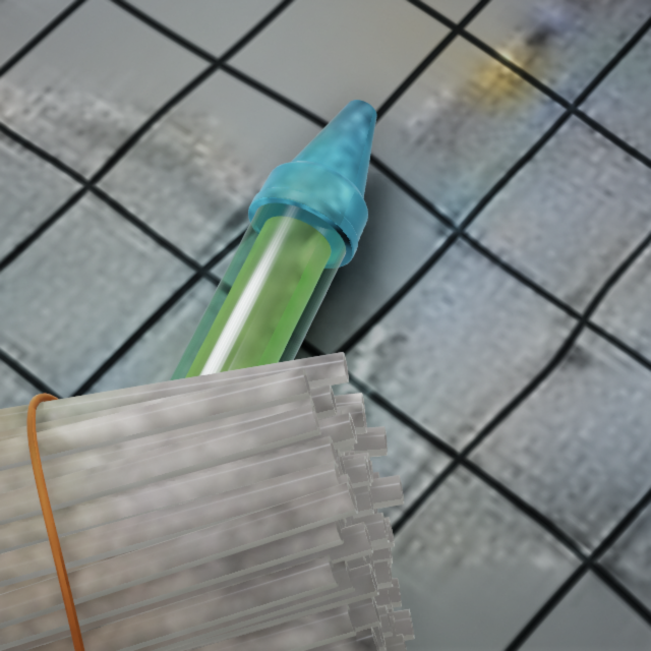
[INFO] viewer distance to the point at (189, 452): 14.6 inches.
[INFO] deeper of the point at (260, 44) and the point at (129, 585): The point at (260, 44).
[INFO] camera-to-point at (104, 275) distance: 19.2 inches.
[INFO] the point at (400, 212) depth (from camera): 19.6 inches.
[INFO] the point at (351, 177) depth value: 18.7 inches.
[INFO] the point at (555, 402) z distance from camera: 18.7 inches.
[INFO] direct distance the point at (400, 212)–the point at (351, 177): 1.0 inches.
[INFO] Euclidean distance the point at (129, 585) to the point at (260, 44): 7.6 inches.
